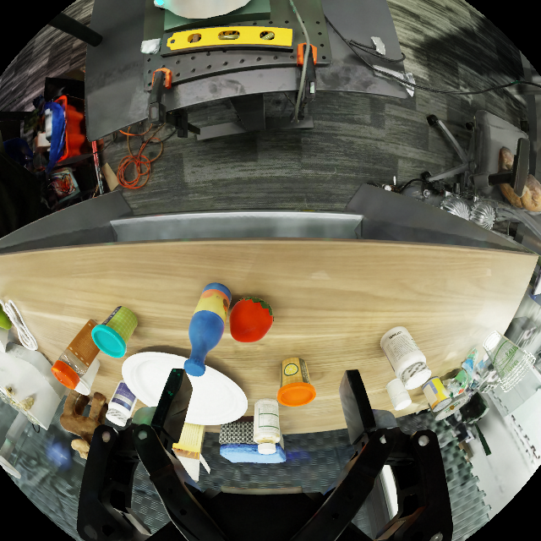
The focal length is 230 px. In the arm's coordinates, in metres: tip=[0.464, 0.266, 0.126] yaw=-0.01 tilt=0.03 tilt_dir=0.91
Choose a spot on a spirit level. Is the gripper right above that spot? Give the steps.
Spirit level: at (286, 37)
Where the gripper would land: (265, 266)
Error right in the image ~ 0.031 m
Error up in the image ~ 0.316 m
Image right, in the arm's axes = (cos(yaw), sin(yaw)) = (cos(-0.01), sin(-0.01)) = (1.000, -0.010)
Image up, in the arm's axes = (-sin(yaw), cos(yaw)) = (0.010, 1.000)
Move = error right * image right + error up * image up = 0.031 * (1.000, -0.010) + 0.316 * (0.010, 1.000) = (0.034, 0.316) m
Target = tip + move = (0.464, 0.266) + (0.034, 0.316) = (0.498, 0.582) m
Distance to move = sqrt(0.034**2 + 0.316**2) = 0.318 m
Lined up (within 0.02 m)? 0.318 >= 0.02, so no
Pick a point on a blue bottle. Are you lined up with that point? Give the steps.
Blue bottle: at (218, 293)
Where the gripper would land: (265, 266)
Error right in the image ~ -0.049 m
Error up in the image ~ -0.019 m
Image right, in the arm's axes = (cos(yaw), sin(yaw)) = (cos(-0.01), sin(-0.01)) = (1.000, -0.010)
Image up, in the arm's axes = (-sin(yaw), cos(yaw)) = (0.010, 1.000)
Move = error right * image right + error up * image up = -0.049 * (1.000, -0.010) + (-0.019) * (0.010, 1.000) = (-0.049, -0.019) m
Target = tip + move = (0.464, 0.266) + (-0.049, -0.019) = (0.415, 0.247) m
Distance to move = sqrt((-0.049)**2 + (-0.019)**2) = 0.053 m
Lined up (within 0.02 m)? 0.053 >= 0.02, so no
